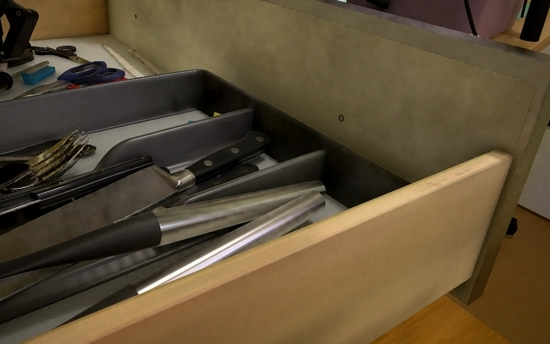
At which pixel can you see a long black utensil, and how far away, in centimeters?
[65, 190], 35.1 centimeters

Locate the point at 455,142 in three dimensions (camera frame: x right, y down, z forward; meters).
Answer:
(0.127, -0.021, 0.328)

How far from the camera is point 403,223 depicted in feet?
0.81

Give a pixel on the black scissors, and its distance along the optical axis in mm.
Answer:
(57,52), 723 mm

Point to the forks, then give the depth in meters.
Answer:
[35,179], 0.385 meters

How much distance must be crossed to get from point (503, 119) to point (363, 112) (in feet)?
0.40

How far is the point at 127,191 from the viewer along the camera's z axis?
0.36m

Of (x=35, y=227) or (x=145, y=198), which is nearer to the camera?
(x=35, y=227)

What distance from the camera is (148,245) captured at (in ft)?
0.92

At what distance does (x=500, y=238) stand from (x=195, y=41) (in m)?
0.43

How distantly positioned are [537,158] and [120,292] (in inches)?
69.84

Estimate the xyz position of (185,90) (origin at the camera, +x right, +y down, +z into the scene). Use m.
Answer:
(-0.104, -0.094, 0.538)

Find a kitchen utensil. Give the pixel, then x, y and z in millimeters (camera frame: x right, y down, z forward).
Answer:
(203, 219), at (-46, 31, 303)

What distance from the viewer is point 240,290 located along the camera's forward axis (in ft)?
0.61

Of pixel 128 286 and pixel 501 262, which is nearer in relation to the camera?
pixel 128 286

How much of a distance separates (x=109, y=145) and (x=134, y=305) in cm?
32.6

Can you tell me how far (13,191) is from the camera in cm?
37.6

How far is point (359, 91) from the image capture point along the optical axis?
0.39m

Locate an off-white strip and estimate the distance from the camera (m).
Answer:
[134, 73], 0.672 m

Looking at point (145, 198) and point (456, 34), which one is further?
point (145, 198)

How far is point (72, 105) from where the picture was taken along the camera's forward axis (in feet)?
1.54

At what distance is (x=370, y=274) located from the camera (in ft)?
0.81
